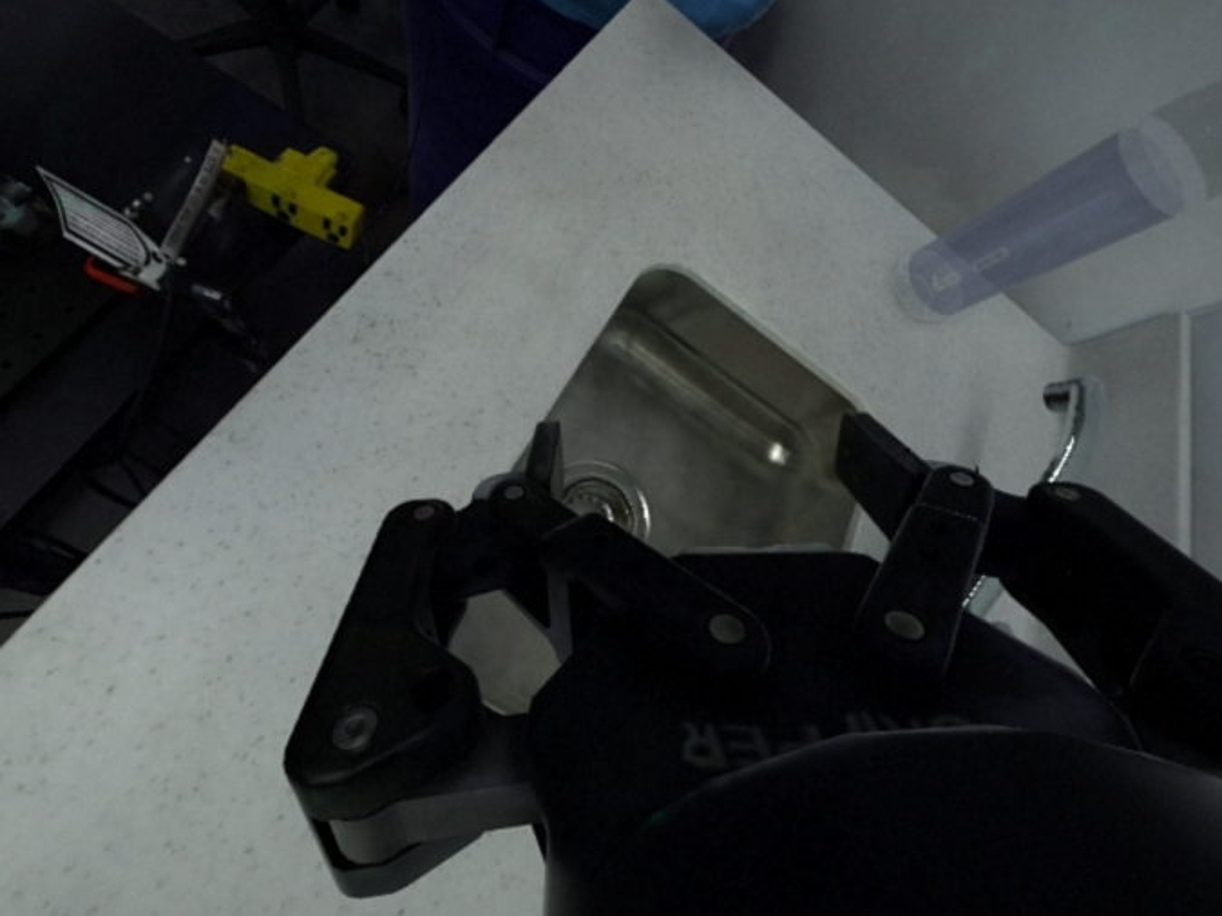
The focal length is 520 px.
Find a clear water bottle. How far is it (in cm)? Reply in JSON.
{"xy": [1168, 172], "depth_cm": 33.8}
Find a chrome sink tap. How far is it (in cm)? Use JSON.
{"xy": [1083, 449], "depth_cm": 33.5}
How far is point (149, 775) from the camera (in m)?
0.243
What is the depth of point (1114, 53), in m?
0.545
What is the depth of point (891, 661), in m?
0.070
